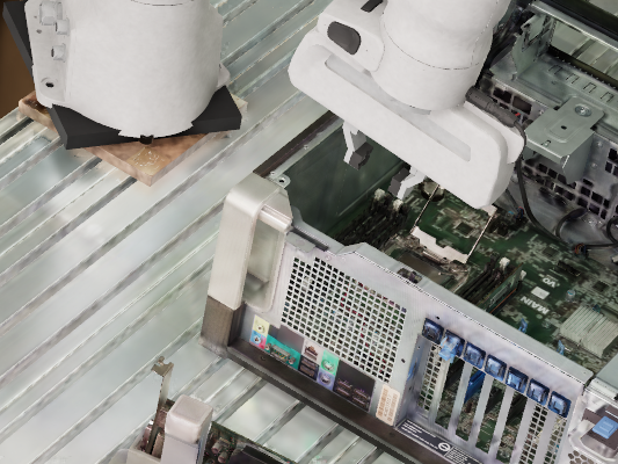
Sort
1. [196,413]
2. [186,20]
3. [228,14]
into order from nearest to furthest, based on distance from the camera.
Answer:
[196,413] < [186,20] < [228,14]

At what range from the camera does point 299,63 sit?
242.5 cm

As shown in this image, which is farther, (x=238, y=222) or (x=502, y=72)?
(x=502, y=72)

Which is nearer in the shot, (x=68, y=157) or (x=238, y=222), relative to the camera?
(x=238, y=222)

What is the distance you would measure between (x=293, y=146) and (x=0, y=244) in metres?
0.295

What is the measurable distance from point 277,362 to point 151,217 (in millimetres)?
239

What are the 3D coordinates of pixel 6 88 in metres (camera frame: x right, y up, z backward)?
(-0.406, 0.192, -4.029)

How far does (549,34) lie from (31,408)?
630 millimetres

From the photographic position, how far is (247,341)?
2.572 metres

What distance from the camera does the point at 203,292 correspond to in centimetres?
264.0

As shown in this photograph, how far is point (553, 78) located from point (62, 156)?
1.505 ft

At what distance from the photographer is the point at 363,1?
2.384 meters

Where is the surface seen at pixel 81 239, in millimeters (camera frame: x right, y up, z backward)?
(-202, -7, -2668)

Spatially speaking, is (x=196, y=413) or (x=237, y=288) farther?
(x=237, y=288)

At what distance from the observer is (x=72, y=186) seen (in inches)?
107.12

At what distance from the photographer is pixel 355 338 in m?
2.590

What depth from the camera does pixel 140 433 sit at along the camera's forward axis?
95.57 inches

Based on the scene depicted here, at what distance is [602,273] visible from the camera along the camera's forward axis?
2.706 m

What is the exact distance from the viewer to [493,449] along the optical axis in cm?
249.1

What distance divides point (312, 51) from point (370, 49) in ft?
0.238

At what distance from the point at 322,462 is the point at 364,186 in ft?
1.040

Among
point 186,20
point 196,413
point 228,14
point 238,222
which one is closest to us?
point 196,413

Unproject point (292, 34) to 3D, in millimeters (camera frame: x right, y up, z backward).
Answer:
(-16, 194, -2947)
